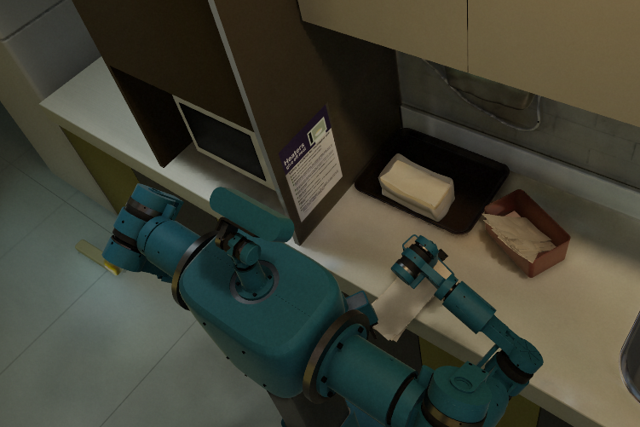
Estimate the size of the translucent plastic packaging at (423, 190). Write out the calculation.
True span ≈ 23.5 cm
Endpoints: (382, 171), (451, 203)
Span in pixels = √((451 - 382)² + (203 - 171)²) = 76 px
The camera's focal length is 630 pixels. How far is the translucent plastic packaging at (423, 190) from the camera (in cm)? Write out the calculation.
Distance from the camera = focal length · true span / span in pixels = 630 · 23.5 / 76 = 194.8 cm
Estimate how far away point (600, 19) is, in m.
1.016
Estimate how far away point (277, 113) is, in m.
1.588
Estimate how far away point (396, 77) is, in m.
2.017
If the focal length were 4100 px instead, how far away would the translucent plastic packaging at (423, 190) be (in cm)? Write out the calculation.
Distance from the camera = focal length · true span / span in pixels = 4100 · 23.5 / 76 = 1267.8 cm
